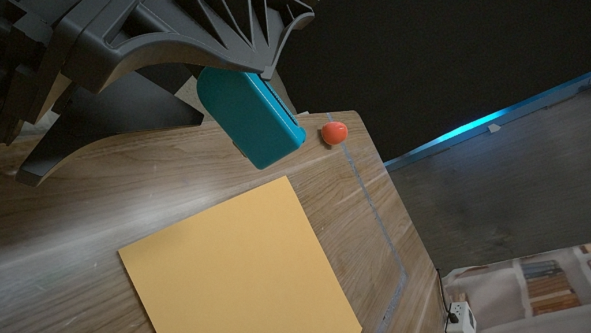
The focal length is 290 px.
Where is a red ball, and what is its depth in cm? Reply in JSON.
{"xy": [329, 132], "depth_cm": 67.1}
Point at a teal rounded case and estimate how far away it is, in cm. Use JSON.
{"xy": [275, 132], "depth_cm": 22.6}
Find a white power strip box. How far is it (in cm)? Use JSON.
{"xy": [464, 317], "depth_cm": 80.0}
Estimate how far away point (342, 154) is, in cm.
75.1
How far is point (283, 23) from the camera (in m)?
0.272
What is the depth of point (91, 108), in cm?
18.4
